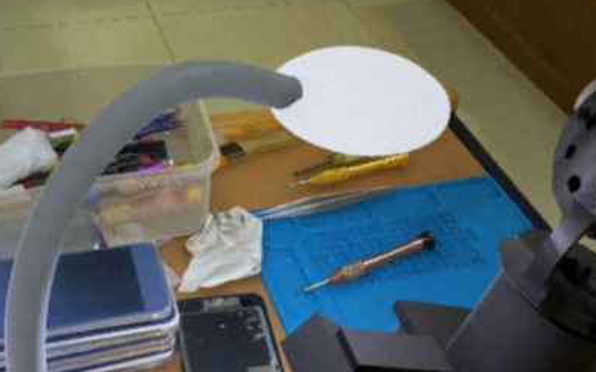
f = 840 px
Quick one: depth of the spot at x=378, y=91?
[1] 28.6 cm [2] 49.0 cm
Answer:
1
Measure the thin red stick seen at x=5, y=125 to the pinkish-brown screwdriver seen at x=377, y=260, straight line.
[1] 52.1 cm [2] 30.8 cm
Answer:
2
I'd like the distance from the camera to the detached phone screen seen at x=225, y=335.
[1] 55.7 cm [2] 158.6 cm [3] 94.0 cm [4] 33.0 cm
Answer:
1
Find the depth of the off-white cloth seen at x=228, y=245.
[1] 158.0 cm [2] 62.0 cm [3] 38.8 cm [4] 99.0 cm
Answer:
2
